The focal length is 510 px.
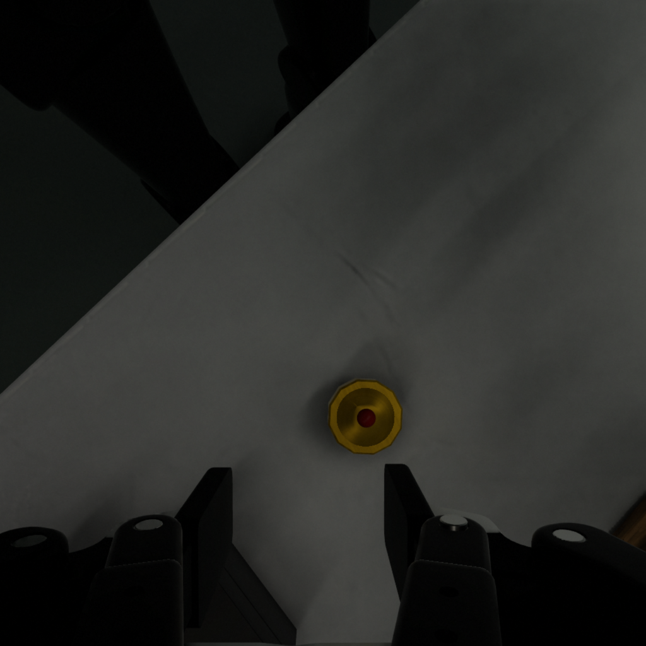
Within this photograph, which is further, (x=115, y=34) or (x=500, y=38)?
(x=115, y=34)

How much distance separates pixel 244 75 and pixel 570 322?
0.995m

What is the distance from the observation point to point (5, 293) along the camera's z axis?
39.99 inches

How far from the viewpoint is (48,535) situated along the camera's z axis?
0.088 meters

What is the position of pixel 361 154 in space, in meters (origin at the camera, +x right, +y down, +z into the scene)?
(0.018, -0.079, 0.240)

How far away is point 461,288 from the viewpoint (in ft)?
0.779

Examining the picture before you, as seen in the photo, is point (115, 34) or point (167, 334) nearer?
point (167, 334)

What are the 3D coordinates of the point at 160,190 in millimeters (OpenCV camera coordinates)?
(-173, -141, 541)

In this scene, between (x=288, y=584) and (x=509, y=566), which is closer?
(x=509, y=566)

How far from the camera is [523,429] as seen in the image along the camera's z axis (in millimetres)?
234

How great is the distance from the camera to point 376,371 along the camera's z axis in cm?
23.5

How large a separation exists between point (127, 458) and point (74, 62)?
0.255 metres

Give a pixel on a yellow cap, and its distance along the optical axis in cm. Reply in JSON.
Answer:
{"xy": [352, 419], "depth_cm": 20.7}

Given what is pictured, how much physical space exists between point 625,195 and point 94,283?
0.985 metres

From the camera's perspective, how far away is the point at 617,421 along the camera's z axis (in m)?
0.235

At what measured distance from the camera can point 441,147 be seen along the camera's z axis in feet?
0.789

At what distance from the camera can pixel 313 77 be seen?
60.3 cm

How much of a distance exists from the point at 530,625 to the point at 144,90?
415 mm
